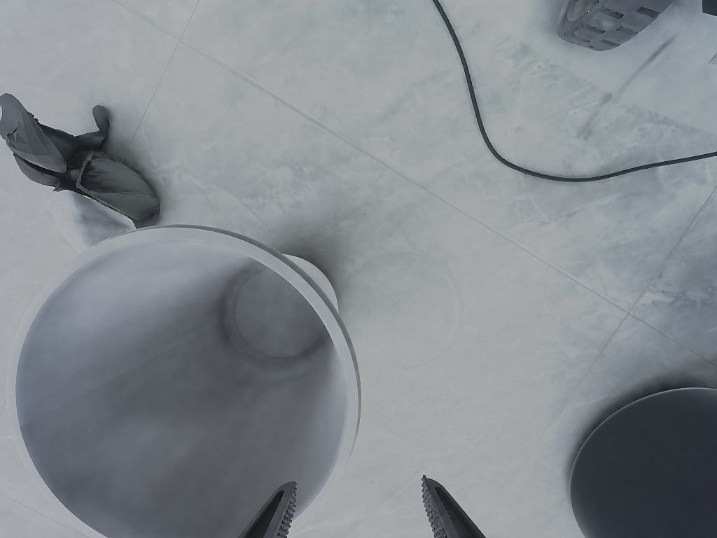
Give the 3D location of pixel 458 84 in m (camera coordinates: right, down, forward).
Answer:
(0.140, -0.259, 0.388)

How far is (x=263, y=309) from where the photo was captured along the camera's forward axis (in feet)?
1.347

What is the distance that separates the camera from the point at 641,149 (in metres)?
0.396

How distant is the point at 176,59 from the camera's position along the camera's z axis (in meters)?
0.384

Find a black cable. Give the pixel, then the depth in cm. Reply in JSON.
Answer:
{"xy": [565, 180], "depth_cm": 39.2}

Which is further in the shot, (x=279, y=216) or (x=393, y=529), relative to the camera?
(x=393, y=529)

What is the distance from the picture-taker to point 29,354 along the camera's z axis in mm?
176

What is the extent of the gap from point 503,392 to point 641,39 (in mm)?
539

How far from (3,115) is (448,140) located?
53.0 centimetres

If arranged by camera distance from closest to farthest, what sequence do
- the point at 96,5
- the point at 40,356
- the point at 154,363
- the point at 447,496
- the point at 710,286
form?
the point at 447,496 < the point at 40,356 < the point at 154,363 < the point at 96,5 < the point at 710,286

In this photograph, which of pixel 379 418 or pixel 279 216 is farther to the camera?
pixel 379 418

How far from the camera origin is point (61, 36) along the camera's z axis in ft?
1.252

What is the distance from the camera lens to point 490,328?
42.3 cm

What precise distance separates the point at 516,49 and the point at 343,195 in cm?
31.2

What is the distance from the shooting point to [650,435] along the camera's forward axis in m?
0.361

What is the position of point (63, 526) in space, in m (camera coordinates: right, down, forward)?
(-0.488, 0.426, 0.457)

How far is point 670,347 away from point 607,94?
39.0cm

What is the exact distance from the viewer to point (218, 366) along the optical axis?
36.3 cm
